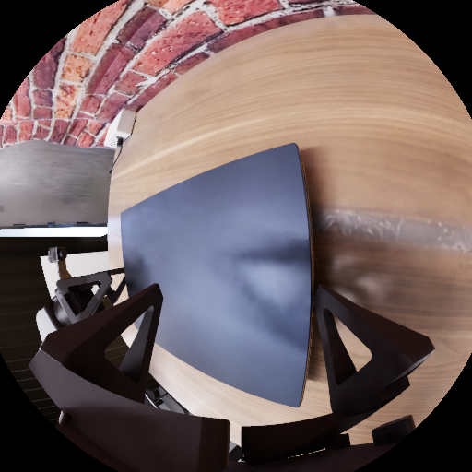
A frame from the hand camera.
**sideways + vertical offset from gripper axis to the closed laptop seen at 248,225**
0.6 centimetres right and 3.0 centimetres up

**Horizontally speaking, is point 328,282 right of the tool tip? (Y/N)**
Y

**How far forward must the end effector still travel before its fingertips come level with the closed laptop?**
3.7 centimetres

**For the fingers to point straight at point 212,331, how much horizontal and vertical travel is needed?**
2.4 centimetres left and 6.7 centimetres down

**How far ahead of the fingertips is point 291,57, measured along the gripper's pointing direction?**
12.3 centimetres

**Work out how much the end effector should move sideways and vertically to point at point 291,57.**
5.7 centimetres right and 19.8 centimetres up

